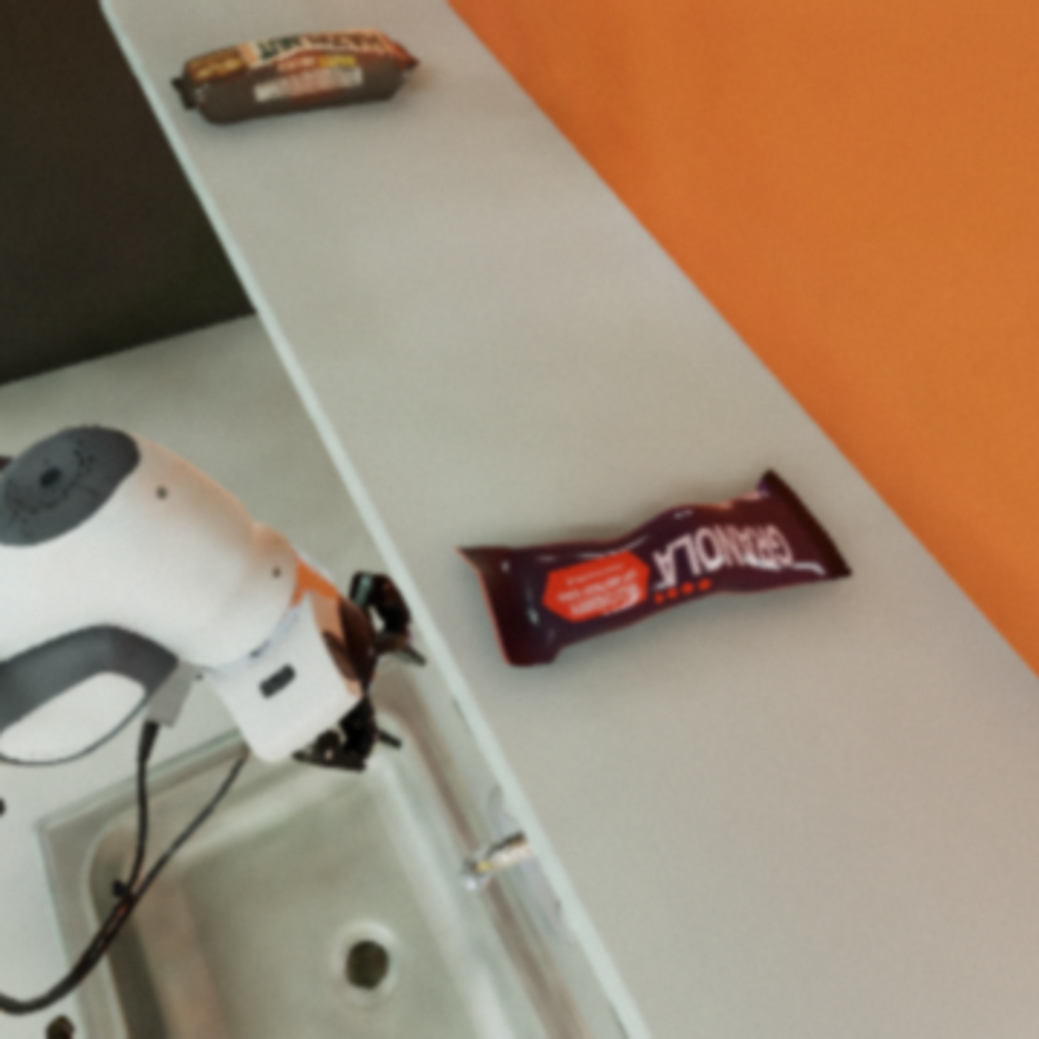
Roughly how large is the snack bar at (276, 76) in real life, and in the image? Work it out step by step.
Real span ≈ 12.7 cm
Edge pixels: (179, 92), (412, 55)
Span in the image = √((412 − 179)² + (92 − 55)²) = 236 px
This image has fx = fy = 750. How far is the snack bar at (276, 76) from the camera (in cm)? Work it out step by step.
Depth = focal length × real span / span in the image = 750 × 12.7 / 236 = 40.4 cm
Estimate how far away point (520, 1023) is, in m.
0.710
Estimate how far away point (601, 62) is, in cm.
38.3
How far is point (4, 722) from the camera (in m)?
0.342
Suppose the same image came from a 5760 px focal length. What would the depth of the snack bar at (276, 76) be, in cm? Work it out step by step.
Depth = focal length × real span / span in the image = 5760 × 12.7 / 236 = 310.0 cm
